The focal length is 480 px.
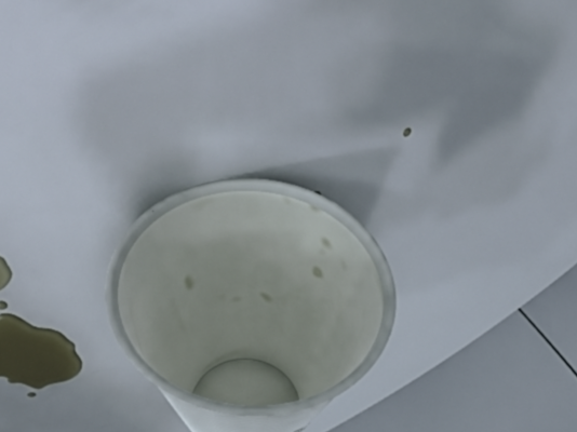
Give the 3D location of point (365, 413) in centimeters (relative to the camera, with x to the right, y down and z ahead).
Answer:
(6.4, 15.6, 36.0)

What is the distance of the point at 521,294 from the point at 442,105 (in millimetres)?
224

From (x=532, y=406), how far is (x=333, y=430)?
0.520 feet

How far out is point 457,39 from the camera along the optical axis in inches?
6.93

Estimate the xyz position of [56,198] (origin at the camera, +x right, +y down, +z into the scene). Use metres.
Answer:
(-0.077, -0.007, 0.147)

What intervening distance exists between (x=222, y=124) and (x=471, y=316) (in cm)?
25.6

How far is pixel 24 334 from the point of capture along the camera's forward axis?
0.17m

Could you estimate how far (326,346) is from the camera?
0.19 m

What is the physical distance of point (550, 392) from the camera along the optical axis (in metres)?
0.32

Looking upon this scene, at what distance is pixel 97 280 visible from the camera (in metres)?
0.17

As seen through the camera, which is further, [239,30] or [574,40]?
[574,40]

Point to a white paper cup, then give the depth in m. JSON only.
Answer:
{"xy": [294, 288], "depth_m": 0.199}

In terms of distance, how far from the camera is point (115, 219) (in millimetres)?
162

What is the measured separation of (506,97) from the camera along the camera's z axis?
208 mm

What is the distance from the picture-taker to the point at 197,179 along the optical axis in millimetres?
167

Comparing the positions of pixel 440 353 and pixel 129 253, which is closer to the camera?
pixel 129 253

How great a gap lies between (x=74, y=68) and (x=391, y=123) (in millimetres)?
121
